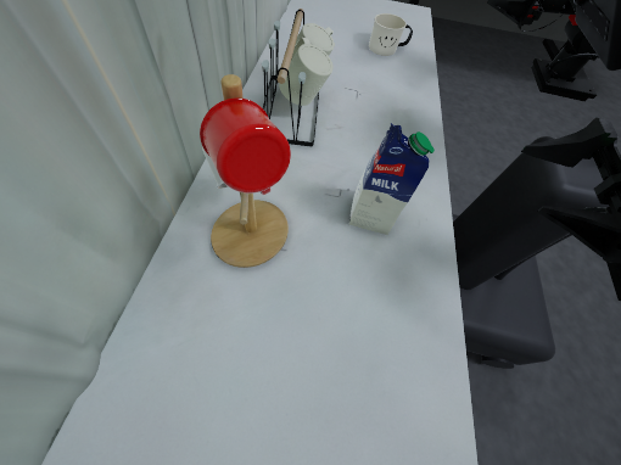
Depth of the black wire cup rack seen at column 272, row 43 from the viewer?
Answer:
Roughly 54.2 centimetres.
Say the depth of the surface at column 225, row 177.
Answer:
Roughly 24.7 centimetres.
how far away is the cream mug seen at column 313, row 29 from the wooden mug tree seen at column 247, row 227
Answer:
Roughly 46.0 centimetres.
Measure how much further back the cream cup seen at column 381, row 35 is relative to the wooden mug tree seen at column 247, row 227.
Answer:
Roughly 28.1 centimetres.
